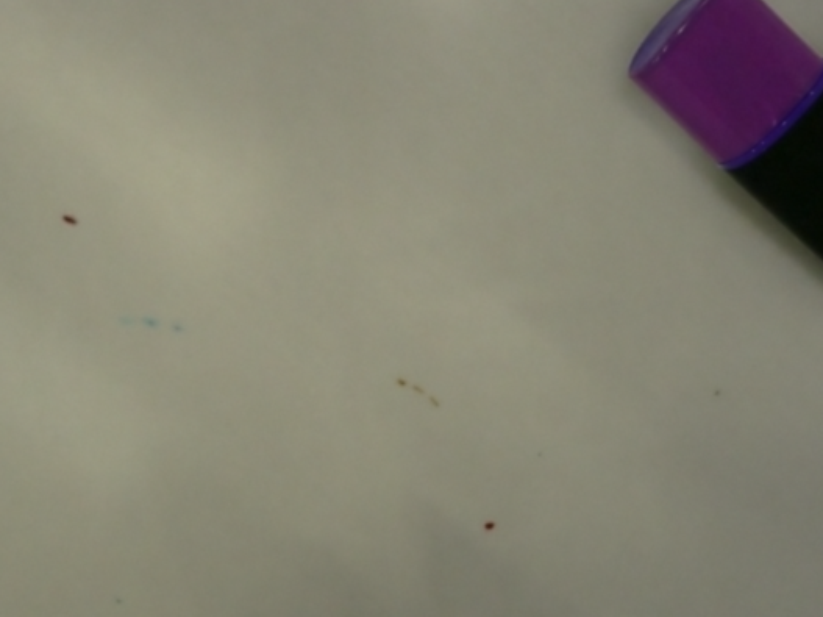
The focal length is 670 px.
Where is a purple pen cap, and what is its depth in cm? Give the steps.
Location: (700, 46)
Edge pixels: (668, 10), (779, 121)
Apparent span = sqrt((779 - 668)^2 + (121 - 10)^2) = 157 px
True span ≈ 3.2 cm
Depth = focal length * true span / apparent span = 670 * 3.2 / 157 = 13.7 cm
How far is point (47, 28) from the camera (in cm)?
15.2
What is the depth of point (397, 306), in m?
0.169
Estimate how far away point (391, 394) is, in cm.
17.7
